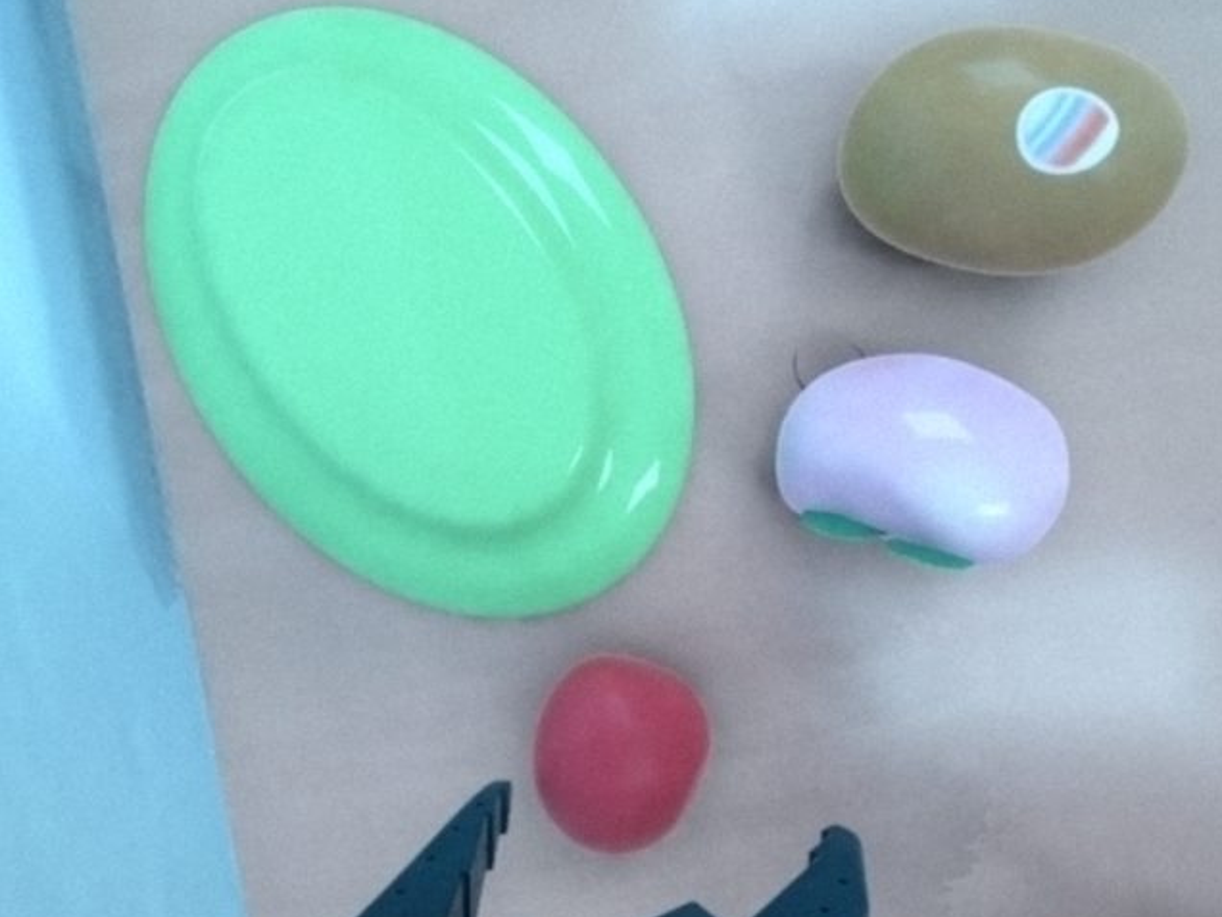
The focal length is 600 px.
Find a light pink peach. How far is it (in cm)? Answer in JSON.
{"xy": [894, 460], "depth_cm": 13.9}
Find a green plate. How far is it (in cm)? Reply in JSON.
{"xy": [429, 354], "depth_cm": 18.6}
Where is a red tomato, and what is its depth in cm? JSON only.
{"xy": [596, 731], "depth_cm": 15.2}
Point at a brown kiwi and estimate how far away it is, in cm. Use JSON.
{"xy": [952, 122], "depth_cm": 13.6}
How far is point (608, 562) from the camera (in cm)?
19.2
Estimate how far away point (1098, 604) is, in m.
0.182
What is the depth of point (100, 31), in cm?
21.5
